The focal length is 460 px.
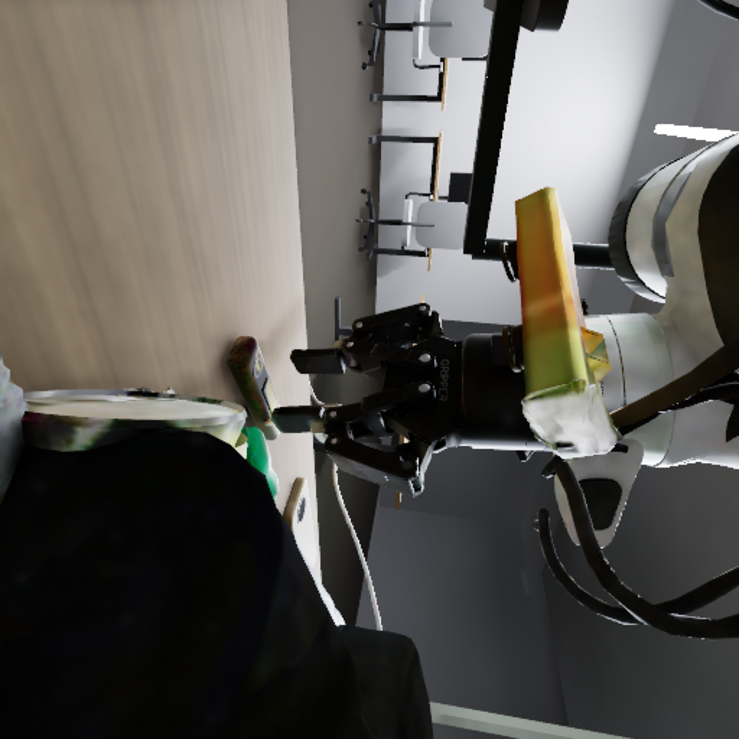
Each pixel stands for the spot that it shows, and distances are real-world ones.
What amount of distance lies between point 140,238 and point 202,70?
10.1cm

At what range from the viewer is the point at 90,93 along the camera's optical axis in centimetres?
15.9

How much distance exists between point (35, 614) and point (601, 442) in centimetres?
17.2

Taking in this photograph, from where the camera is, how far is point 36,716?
0.289ft

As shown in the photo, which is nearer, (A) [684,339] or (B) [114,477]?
(B) [114,477]

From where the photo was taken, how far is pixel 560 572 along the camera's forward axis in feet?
0.705

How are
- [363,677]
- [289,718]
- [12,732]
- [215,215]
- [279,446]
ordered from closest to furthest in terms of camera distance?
[12,732], [289,718], [363,677], [215,215], [279,446]

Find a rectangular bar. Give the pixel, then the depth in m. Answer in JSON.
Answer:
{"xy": [248, 384], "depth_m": 0.300}

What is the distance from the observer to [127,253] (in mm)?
187

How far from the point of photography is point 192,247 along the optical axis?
236 millimetres

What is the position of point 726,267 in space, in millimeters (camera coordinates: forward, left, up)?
(203, -158, 45)

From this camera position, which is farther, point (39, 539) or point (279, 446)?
point (279, 446)

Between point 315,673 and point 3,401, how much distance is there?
0.371 feet

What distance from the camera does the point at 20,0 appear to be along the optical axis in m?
0.131

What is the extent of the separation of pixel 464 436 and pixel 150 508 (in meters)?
0.194

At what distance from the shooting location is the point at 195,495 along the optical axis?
10.7 centimetres

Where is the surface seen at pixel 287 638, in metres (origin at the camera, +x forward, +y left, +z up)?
(0.128, 0.023, -0.075)

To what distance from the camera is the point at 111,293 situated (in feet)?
0.590
